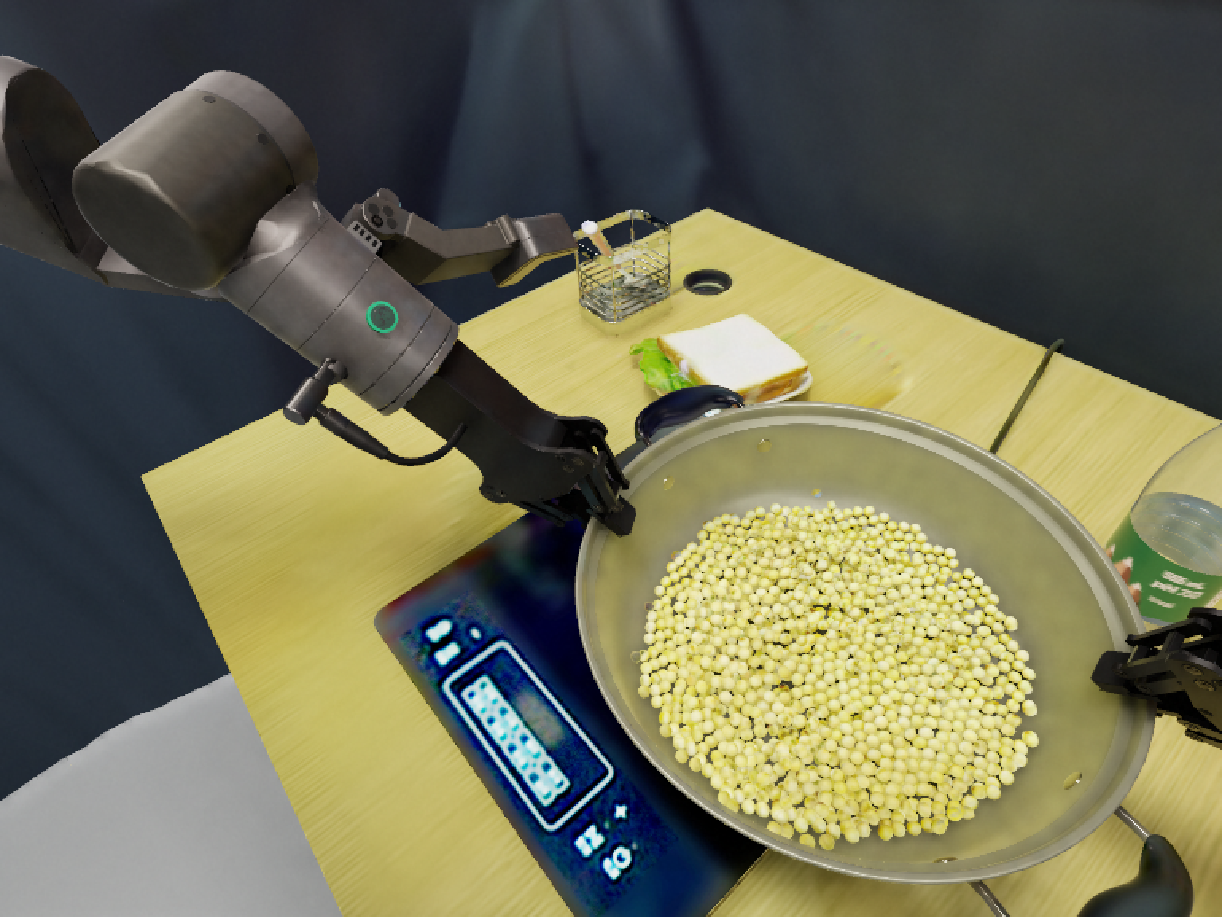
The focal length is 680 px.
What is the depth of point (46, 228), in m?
0.271
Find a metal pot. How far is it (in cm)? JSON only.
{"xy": [1004, 524], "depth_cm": 40.6}
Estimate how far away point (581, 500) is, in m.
0.393
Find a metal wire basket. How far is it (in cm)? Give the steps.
Position in the image: (645, 304)
Endpoints: (577, 274), (669, 272)
Span in pixels = √((669 − 577)² + (274 − 272)²) = 92 px
Real span ≈ 10.9 cm
Distance = focal length × real span ÷ span in pixels = 680 × 10.9 ÷ 92 = 80.6 cm
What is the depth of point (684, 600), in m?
0.430
